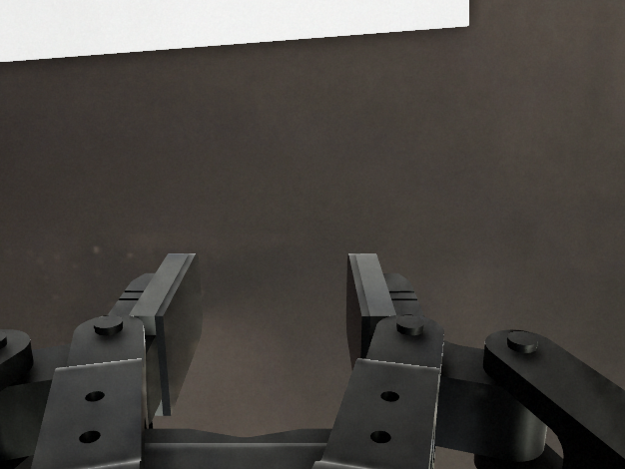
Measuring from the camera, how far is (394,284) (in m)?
0.148

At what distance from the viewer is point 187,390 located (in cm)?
38.7

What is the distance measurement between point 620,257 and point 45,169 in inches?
12.47

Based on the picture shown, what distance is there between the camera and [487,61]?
331mm

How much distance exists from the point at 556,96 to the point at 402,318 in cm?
26.1

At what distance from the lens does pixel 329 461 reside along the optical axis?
0.074 m

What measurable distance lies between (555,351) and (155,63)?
270 millimetres

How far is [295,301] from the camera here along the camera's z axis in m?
0.370

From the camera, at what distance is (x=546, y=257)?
1.198ft

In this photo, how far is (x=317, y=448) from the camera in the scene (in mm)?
86

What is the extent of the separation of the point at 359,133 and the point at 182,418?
0.657ft

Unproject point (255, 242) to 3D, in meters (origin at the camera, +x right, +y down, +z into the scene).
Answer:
(-0.031, 0.005, 0.359)

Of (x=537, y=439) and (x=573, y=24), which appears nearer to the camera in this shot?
(x=537, y=439)

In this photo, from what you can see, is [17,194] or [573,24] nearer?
[573,24]

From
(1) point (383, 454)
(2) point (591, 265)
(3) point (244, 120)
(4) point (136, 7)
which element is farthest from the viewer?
(2) point (591, 265)

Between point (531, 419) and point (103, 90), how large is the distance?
0.284m

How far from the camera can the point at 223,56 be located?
0.327 meters

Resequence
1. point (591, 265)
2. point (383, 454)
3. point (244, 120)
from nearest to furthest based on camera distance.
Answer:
point (383, 454), point (244, 120), point (591, 265)

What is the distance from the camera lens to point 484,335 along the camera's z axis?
380 mm

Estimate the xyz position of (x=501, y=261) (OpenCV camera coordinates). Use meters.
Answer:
(0.106, 0.015, 0.365)

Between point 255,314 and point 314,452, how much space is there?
0.289 meters

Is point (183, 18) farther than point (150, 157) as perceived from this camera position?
No

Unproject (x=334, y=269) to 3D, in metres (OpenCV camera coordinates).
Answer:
(0.013, 0.020, 0.365)
